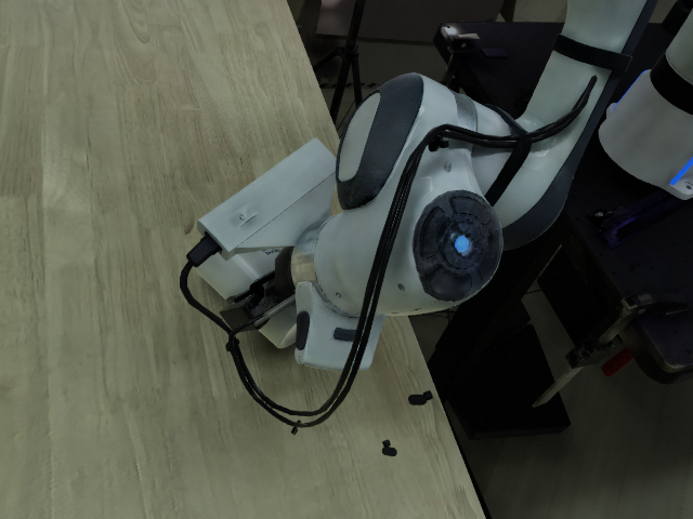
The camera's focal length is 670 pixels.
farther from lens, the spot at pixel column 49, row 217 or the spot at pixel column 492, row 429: The spot at pixel column 492, row 429
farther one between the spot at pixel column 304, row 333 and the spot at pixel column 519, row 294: The spot at pixel column 519, row 294
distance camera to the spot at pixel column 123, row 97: 91.6 cm
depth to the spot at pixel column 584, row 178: 91.7 cm
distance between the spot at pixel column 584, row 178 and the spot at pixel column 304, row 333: 55.1 cm
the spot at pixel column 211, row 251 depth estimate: 53.4 cm
